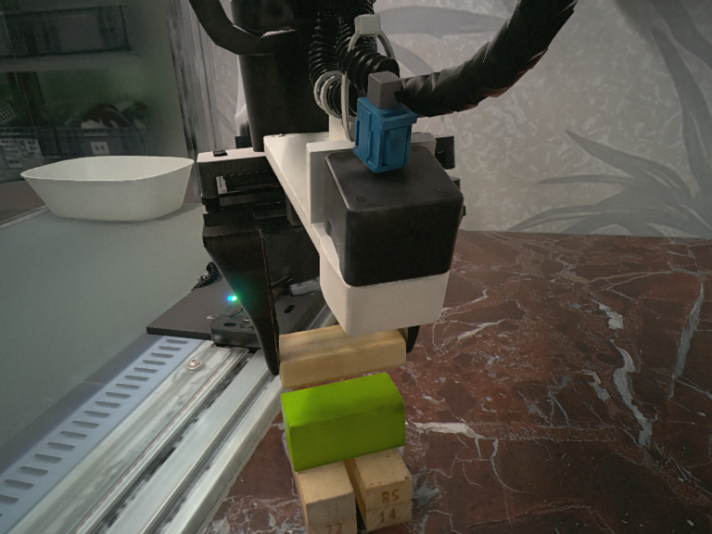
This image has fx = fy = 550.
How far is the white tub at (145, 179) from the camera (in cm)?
78.6
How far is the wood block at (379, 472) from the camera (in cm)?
26.0
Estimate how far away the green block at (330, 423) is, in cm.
27.5
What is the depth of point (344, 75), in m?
0.150
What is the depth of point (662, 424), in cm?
34.3
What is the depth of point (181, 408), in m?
0.378
